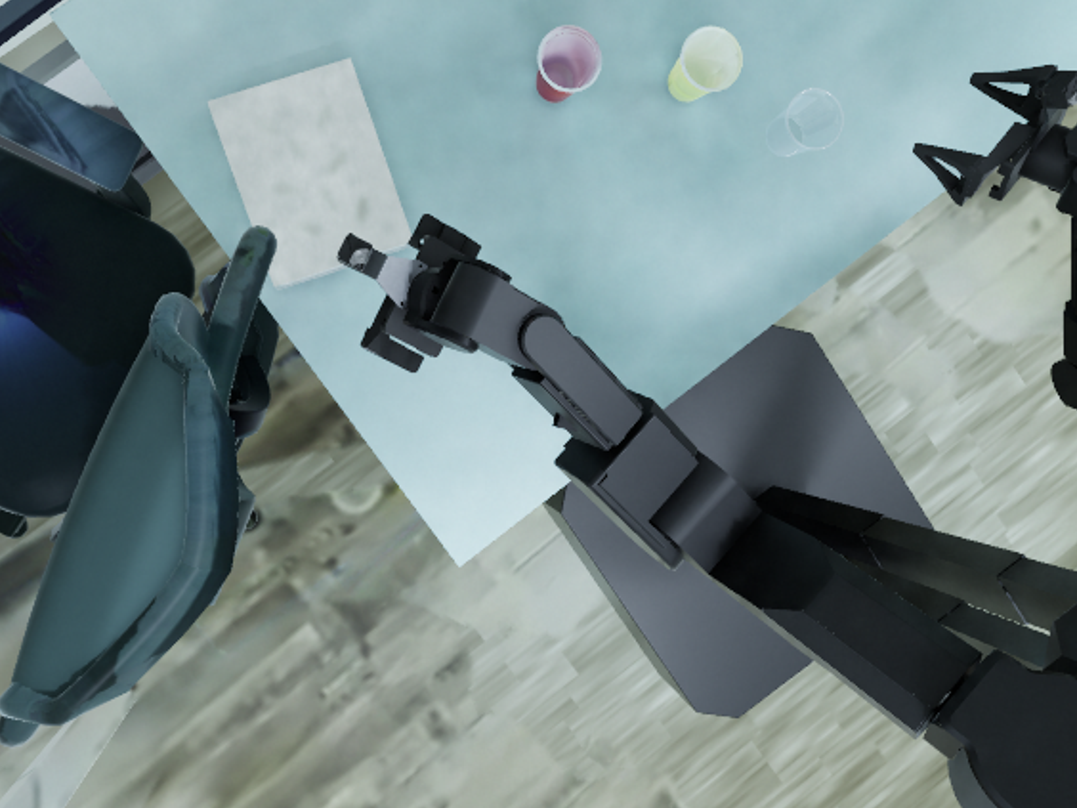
Is the yellow cup at pixel (699,71)'s width under 100 mm?
yes
For this photo, is the red cup at pixel (570,75) or the office chair closer to the camera?
the red cup
